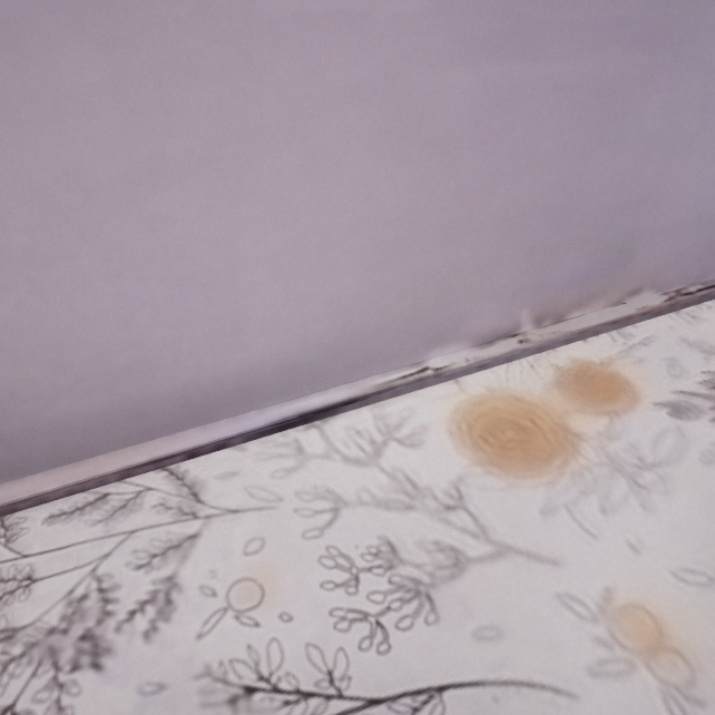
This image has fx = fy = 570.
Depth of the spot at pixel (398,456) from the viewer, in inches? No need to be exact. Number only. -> 7
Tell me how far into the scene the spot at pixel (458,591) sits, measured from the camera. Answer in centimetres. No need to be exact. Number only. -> 14
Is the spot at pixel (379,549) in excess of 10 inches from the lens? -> no
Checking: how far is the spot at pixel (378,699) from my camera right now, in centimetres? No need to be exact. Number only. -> 12
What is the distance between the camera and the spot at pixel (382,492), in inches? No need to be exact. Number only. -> 7
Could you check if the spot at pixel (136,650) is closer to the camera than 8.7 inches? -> yes
